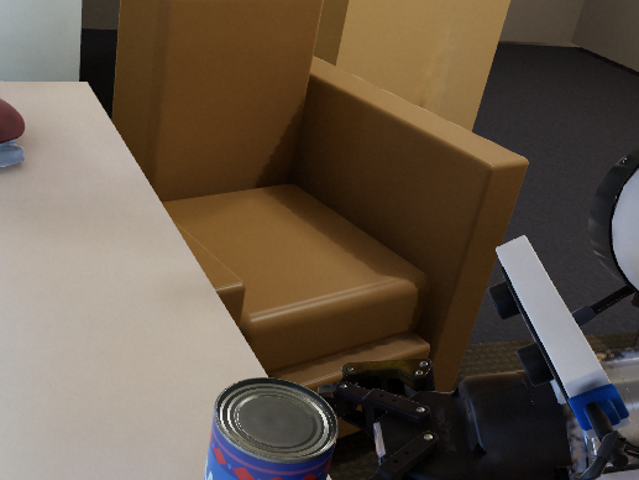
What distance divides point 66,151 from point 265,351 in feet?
1.877

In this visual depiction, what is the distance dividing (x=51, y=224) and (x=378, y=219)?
1.021 m

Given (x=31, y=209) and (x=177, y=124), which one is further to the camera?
(x=177, y=124)

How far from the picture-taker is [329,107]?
1.876 metres

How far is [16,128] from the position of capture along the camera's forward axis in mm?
1016

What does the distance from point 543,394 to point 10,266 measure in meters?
0.525

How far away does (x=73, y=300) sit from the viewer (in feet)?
2.474

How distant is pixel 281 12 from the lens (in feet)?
5.783

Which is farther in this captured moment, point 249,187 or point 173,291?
point 249,187

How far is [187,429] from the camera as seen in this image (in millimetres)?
628

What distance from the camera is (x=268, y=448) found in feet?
1.524

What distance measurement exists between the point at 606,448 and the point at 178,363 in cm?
40.4

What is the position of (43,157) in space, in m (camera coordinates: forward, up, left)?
(1.022, 0.105, 0.348)

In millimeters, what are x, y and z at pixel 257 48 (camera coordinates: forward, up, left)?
(1766, 401, 132)

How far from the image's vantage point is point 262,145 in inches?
74.72

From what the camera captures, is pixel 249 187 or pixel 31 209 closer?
pixel 31 209

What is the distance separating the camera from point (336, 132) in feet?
6.134

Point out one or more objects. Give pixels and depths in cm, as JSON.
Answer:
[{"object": "blue can", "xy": [277, 443], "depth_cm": 47.1}]
